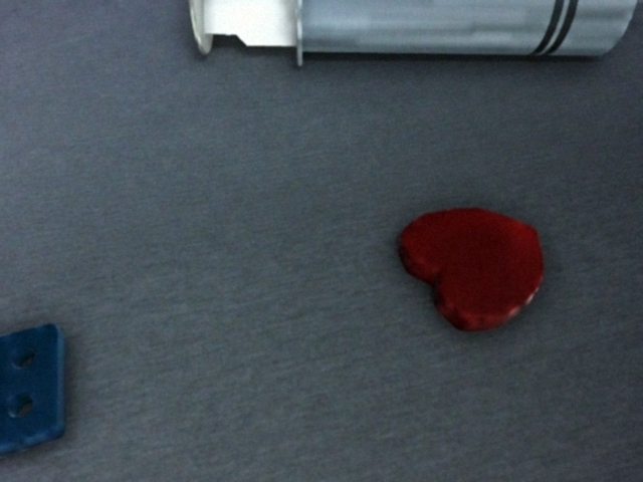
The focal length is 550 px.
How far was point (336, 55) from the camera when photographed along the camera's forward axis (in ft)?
1.168

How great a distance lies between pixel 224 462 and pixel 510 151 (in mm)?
219

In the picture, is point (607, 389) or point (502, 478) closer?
point (502, 478)

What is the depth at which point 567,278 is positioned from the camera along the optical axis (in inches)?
10.00

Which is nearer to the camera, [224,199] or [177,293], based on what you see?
[177,293]

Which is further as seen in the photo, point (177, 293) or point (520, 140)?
point (520, 140)

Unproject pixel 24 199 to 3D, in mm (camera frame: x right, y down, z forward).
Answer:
(-152, -21, 279)

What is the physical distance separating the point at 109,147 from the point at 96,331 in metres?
0.116

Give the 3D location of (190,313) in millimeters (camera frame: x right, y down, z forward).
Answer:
(-58, 32, 240)

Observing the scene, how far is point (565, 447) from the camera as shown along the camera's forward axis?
0.682 feet

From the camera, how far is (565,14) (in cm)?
31.1

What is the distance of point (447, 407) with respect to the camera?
0.711ft

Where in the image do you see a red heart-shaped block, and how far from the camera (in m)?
(495, 274), 0.238 m

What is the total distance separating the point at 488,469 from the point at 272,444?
0.266 feet

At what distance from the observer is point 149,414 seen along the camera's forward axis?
0.700ft

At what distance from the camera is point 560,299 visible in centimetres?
24.7

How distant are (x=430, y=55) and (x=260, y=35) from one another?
0.365 ft

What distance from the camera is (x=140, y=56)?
35.3 centimetres
